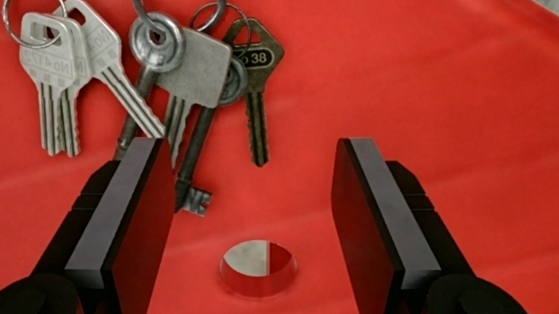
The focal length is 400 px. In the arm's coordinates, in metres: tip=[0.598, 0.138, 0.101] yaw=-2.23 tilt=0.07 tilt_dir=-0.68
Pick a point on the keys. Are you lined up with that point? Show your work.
Keys: pixel (192, 54)
Where the gripper would land: (252, 98)
Error right in the picture ≈ -0.018 m
Error up in the picture ≈ 0.017 m
Picture right, in the arm's axes = (cos(yaw), sin(yaw)) = (cos(-2.23), sin(-2.23)) = (-0.612, -0.790)
Picture up, in the arm's axes = (-sin(yaw), cos(yaw)) = (0.790, -0.612)
Move = error right × picture right + error up × picture up = -0.018 × (-0.612, -0.790) + 0.017 × (0.790, -0.612) = (0.024, 0.004) m
New position = tip + move = (0.598, 0.138) + (0.024, 0.004) = (0.622, 0.142) m
Distance to move = √(0.024² + 0.004²) = 0.024 m
Lined up (within 0.02 m)? 0.024 ≥ 0.02, so no
